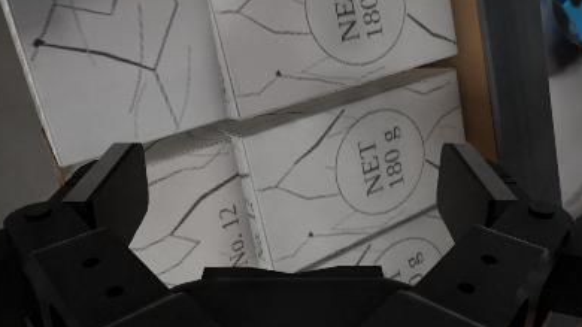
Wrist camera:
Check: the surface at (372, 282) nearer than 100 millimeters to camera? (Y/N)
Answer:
Y
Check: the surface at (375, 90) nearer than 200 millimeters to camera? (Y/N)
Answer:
N
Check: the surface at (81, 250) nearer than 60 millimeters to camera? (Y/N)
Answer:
N
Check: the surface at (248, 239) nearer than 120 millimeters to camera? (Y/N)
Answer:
N
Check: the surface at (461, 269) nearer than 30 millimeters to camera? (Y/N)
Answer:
N
